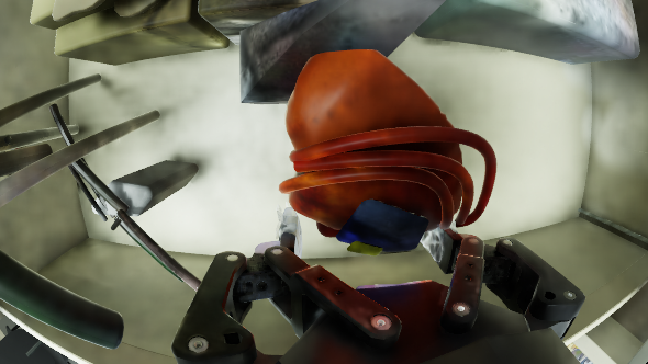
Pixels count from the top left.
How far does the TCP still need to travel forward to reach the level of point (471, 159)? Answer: In the gripper's forward direction, the gap from the tips to point (471, 159) measures 5.7cm.
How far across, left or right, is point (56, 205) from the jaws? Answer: The off-center distance of point (56, 205) from the gripper centerline is 30.4cm to the left.
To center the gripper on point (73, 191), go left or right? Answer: Relative to my fingers, point (73, 191) is on my left.
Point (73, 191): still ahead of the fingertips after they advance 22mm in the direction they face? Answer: yes
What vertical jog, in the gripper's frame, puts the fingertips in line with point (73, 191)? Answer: The TCP, moving up or down in the tool frame to center on point (73, 191), needs to go 1.3cm down.
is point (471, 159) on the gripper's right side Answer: yes
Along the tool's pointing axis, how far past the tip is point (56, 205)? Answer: Depth-wise, along the approach, point (56, 205) lies in front of the fingers by 2.0cm.
